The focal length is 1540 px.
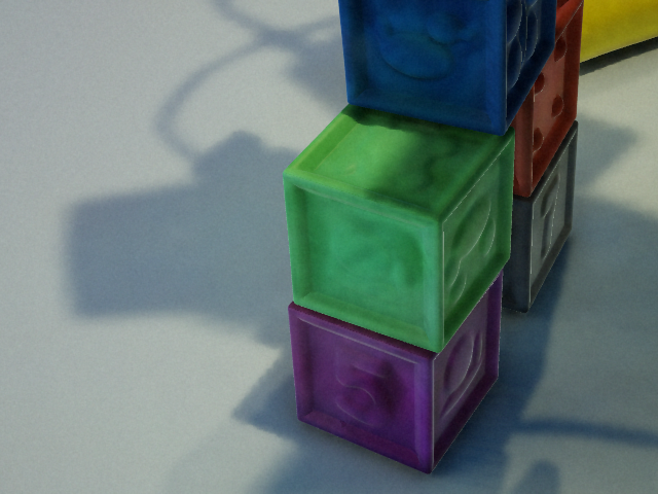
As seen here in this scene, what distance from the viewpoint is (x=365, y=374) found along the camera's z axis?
50.8 cm

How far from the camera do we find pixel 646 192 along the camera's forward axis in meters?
0.630

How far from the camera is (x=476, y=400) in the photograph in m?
0.538

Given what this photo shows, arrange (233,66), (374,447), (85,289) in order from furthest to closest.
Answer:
(233,66) > (85,289) > (374,447)

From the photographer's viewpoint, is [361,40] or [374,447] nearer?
[361,40]

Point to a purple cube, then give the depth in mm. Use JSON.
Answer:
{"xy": [432, 391], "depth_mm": 494}

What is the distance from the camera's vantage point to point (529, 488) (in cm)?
51.2

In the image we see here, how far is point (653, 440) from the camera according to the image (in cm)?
52.6

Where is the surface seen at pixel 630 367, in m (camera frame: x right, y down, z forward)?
(0.108, 0.043, 0.553)

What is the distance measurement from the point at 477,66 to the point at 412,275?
6.7 centimetres

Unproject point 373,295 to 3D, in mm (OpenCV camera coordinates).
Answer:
(14, 15, 487)

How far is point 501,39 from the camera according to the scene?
458 mm

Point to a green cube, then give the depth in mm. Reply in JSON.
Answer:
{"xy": [414, 277], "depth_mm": 473}

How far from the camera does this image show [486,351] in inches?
21.16

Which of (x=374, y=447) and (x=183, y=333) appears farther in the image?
(x=183, y=333)

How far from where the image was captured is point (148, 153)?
0.669 meters

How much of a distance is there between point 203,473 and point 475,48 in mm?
172

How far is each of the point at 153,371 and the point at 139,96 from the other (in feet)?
0.598

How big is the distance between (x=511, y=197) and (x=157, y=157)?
214 mm
